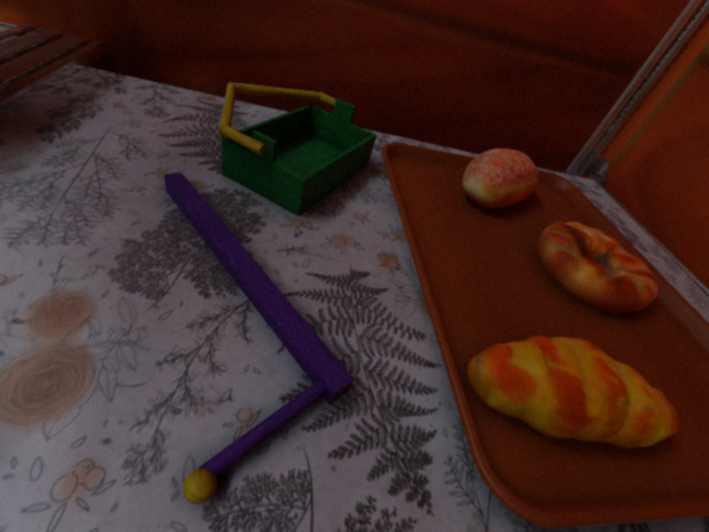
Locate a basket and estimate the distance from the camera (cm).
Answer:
(291, 151), 37.0 cm

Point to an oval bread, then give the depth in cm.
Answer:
[487, 183], 35.3 cm

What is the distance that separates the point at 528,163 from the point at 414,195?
0.13 meters

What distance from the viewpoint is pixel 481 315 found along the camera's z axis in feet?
0.88

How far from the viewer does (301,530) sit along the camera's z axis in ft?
0.50

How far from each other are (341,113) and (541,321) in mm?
277

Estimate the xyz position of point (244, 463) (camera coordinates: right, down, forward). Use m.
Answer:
(-0.051, 0.091, 0.164)

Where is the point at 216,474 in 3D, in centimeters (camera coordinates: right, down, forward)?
(-5.9, 8.9, 15.1)

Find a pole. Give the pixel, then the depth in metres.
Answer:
(237, 263), 0.231 metres

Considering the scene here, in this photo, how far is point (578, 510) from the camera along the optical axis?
0.17 meters

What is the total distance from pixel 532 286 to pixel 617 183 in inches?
15.08

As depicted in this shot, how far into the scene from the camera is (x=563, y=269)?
0.999 feet

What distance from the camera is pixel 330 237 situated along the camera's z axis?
29.4 cm

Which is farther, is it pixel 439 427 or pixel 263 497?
pixel 439 427

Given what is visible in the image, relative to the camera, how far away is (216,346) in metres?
0.20

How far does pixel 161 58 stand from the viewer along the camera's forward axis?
18.50 inches

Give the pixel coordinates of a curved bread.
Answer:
(575,262)

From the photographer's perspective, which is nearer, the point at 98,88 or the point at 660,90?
the point at 98,88

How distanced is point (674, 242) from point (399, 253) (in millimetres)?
412

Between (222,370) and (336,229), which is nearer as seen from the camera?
(222,370)

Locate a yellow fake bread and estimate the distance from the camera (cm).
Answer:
(535, 381), 19.8 cm

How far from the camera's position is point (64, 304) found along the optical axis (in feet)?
0.65
